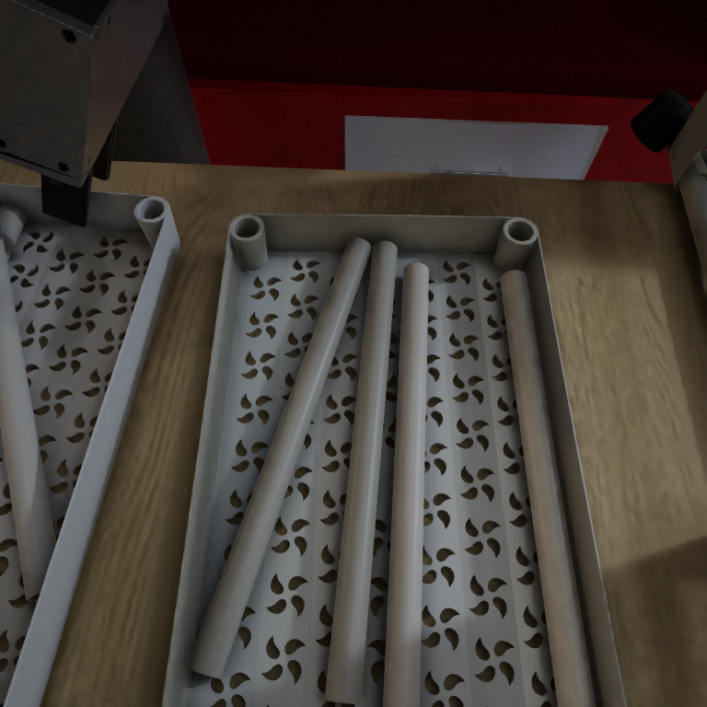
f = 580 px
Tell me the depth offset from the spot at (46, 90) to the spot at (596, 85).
It's 37.3 inches farther away.
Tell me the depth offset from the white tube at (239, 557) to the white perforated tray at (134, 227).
It's 4.6 inches farther away.
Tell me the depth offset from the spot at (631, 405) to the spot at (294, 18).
It's 34.7 inches farther away.
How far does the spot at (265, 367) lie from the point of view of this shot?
The depth is 14.2 inches.
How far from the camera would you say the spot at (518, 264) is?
15.1 inches or so.
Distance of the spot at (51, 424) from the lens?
It's roughly 13.2 inches from the lens.
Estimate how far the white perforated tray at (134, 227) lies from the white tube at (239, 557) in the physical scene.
roughly 9.5 inches
